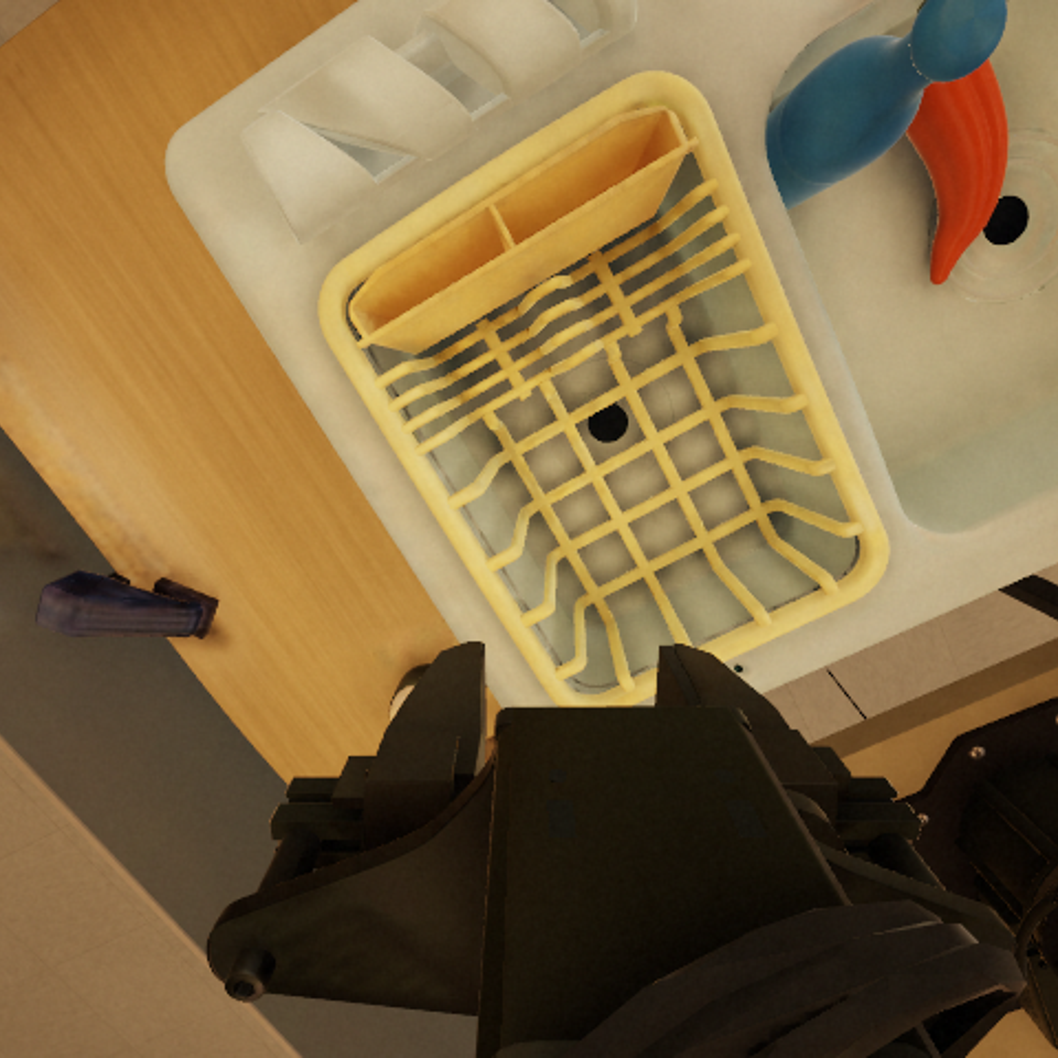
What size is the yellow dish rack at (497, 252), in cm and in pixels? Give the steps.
Physical span ≈ 18.3 cm
Edge pixels: (487, 163), (734, 656)
Apparent span = √((734 - 487)² + (656 - 163)²) = 551 px
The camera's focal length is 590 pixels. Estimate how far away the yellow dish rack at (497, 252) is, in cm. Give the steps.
Distance from the camera = focal length × physical span / apparent span = 590 × 18.3 / 551 = 19.6 cm
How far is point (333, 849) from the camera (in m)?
0.092
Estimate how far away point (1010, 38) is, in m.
0.216
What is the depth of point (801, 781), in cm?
8.6
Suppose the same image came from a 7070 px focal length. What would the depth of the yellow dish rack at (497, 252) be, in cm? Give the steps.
Distance from the camera = focal length × physical span / apparent span = 7070 × 18.3 / 551 = 234.8 cm
